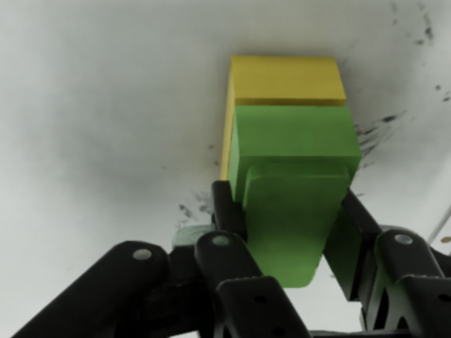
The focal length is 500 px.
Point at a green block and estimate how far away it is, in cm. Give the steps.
Pixel: (277, 181)
Opposite edges: (232, 196), (346, 196)
Span in pixels = 346 − 232 = 114 px
Actual span ≈ 3.1 cm
Depth = focal length × actual span ÷ span in pixels = 500 × 3.1 ÷ 114 = 13.6 cm
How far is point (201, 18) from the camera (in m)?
0.143
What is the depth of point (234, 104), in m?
0.143
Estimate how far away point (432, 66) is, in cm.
15.8
